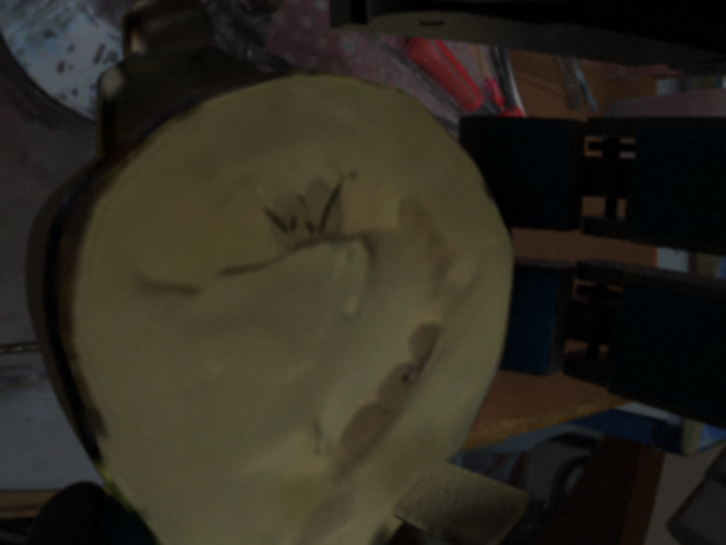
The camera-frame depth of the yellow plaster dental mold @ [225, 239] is eleven centimetres.
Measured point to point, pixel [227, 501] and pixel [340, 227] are five centimetres apart.
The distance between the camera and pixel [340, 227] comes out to thirteen centimetres.
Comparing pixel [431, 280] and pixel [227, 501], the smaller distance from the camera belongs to pixel [227, 501].
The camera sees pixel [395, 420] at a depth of fourteen centimetres.
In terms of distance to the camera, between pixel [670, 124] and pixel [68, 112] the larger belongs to pixel [68, 112].
